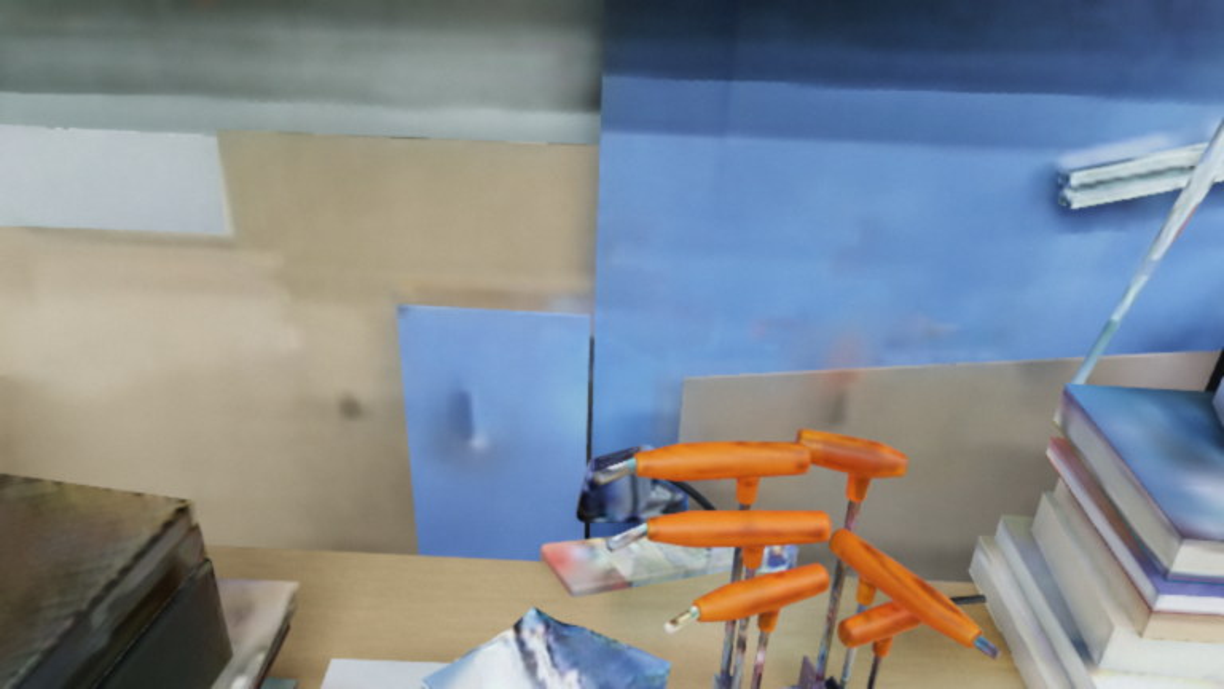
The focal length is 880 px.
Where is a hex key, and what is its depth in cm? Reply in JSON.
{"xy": [687, 458], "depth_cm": 44.0}
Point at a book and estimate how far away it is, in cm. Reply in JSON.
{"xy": [1086, 496], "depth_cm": 58.9}
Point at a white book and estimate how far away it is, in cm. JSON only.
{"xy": [1076, 664], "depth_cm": 57.4}
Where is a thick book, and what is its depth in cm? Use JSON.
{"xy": [1189, 659], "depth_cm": 55.0}
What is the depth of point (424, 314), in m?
0.88
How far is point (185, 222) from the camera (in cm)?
92.7
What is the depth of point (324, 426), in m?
1.04
